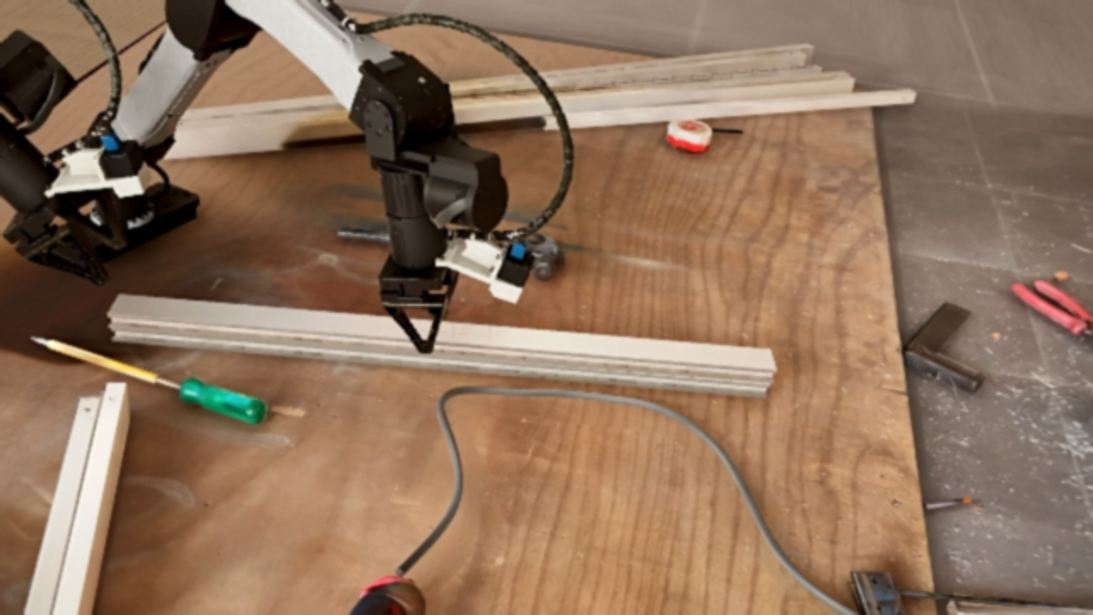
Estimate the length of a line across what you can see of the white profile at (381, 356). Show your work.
Actual span ≈ 70.9 cm
Edges: (116, 334), (766, 390)
Span in the image = √((766 - 116)² + (390 - 334)²) = 652 px
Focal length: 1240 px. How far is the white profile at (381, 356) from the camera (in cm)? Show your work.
Depth = focal length × actual span / span in the image = 1240 × 70.9 / 652 = 134.8 cm
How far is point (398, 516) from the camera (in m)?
1.13
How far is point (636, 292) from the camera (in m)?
1.52
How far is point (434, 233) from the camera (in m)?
1.21
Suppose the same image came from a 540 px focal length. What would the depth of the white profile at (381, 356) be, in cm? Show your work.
Depth = focal length × actual span / span in the image = 540 × 70.9 / 652 = 58.7 cm
